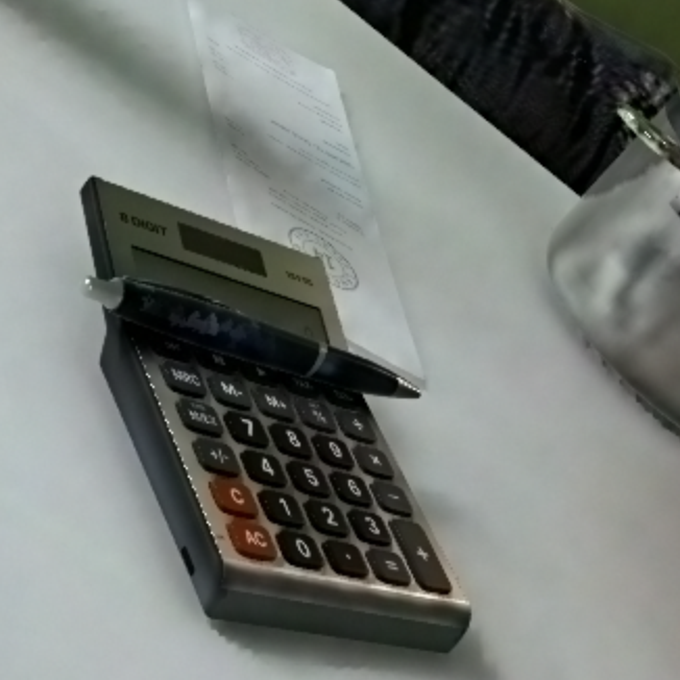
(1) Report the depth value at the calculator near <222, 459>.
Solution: 43.5 centimeters
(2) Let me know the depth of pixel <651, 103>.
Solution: 136.5 centimeters
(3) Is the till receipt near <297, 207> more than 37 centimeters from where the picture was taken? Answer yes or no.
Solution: Yes
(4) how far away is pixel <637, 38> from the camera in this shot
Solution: 149.2 centimeters
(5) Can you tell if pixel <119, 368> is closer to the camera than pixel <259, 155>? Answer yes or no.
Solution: Yes
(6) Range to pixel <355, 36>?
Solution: 89.4 centimeters
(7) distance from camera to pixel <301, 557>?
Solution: 42.8 centimeters
